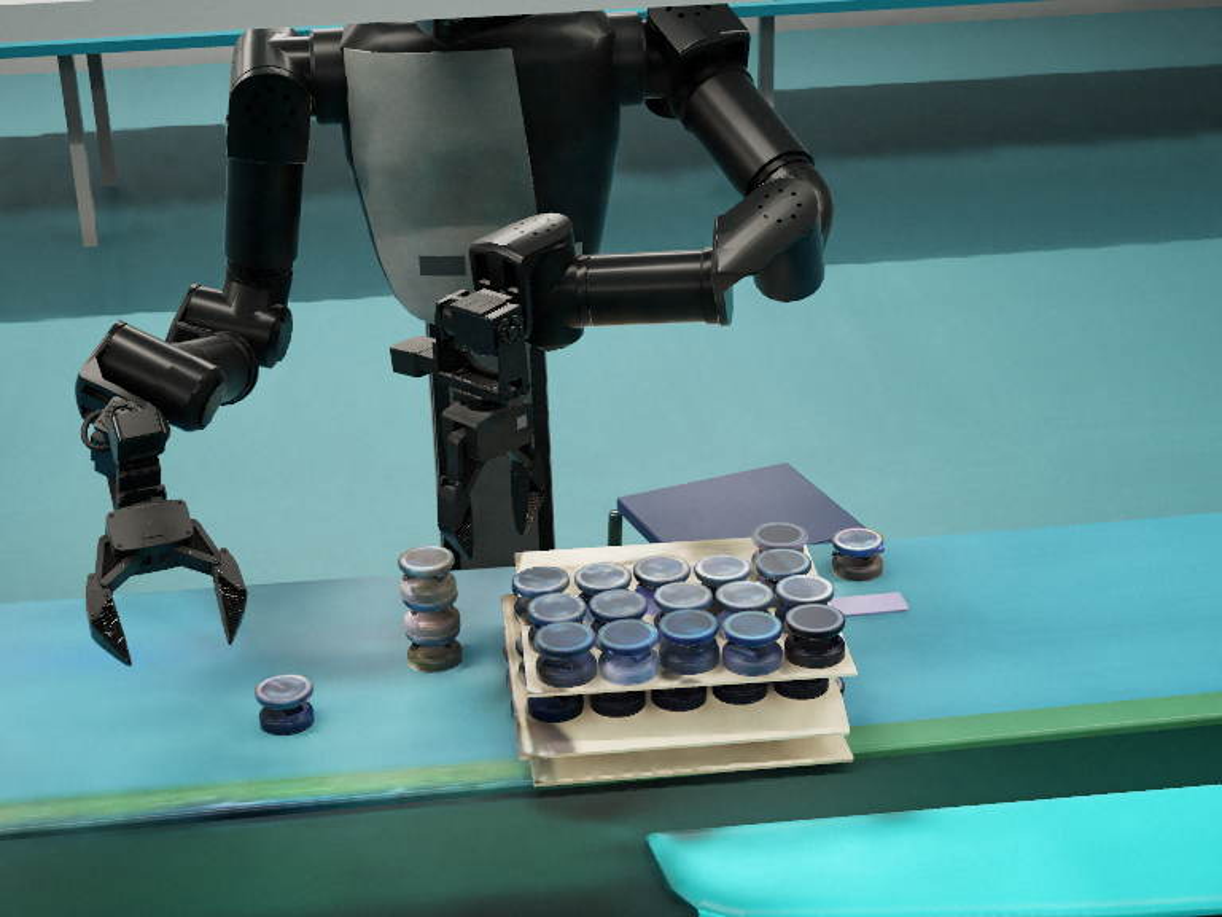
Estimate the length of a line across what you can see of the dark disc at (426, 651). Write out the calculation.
True span ~ 6.1 cm
Edges: (407, 653), (462, 650)
Span in pixels = sqrt((462 - 407)**2 + (653 - 650)**2) = 55 px
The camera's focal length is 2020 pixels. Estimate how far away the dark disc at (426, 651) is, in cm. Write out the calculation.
Distance = focal length * true span / span in pixels = 2020 * 6.1 / 55 = 224.0 cm
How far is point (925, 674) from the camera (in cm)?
221.2
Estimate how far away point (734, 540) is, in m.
2.315
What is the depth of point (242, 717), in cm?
216.9
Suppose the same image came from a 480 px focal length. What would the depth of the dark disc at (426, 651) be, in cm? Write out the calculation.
Distance = focal length * true span / span in pixels = 480 * 6.1 / 55 = 53.2 cm
